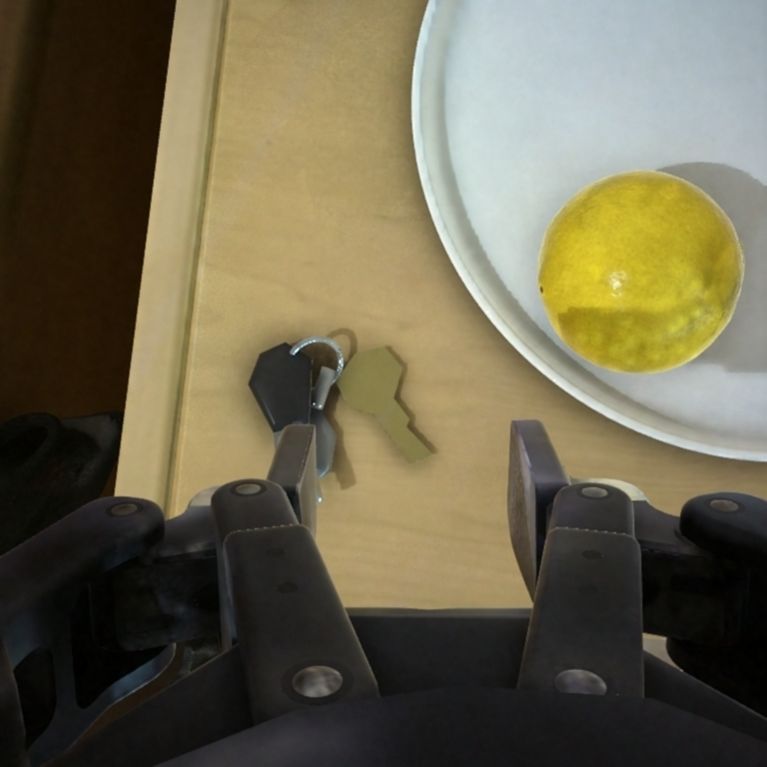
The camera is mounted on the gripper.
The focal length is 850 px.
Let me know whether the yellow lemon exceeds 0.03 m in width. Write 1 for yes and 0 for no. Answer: 1
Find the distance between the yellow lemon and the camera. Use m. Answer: 0.264 m
